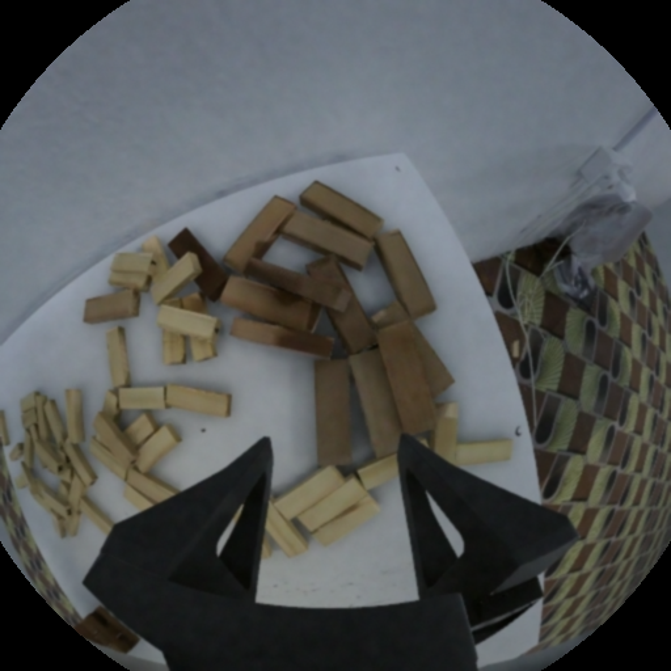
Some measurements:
The gap between the jaw tips and the light block at column 189, row 269 is about 0.156m.
Centering the claw on the surface at column 285, row 302 means moving it 0.032m left and 0.040m up.
Before approaching the surface at column 384, row 447, the arm must first move 0.033m right and 0.043m down.
The approach depth from the fingertips to the brown block at column 325, row 400 is about 0.061m.
